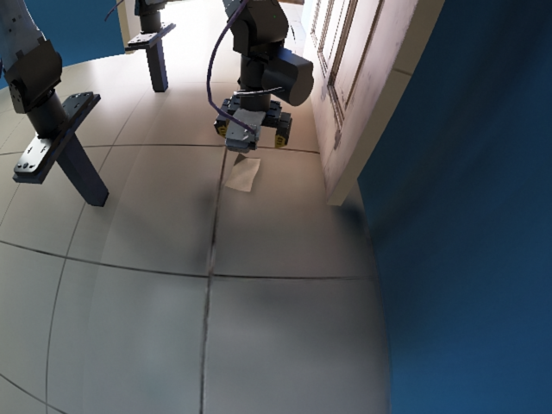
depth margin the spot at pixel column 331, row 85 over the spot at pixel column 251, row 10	270 mm
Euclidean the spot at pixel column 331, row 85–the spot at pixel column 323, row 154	174 mm
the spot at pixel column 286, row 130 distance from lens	431 mm
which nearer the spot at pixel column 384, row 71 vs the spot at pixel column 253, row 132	the spot at pixel column 384, row 71
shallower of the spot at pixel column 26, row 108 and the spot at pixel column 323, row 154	the spot at pixel column 26, row 108
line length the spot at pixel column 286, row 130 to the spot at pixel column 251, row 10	222 mm
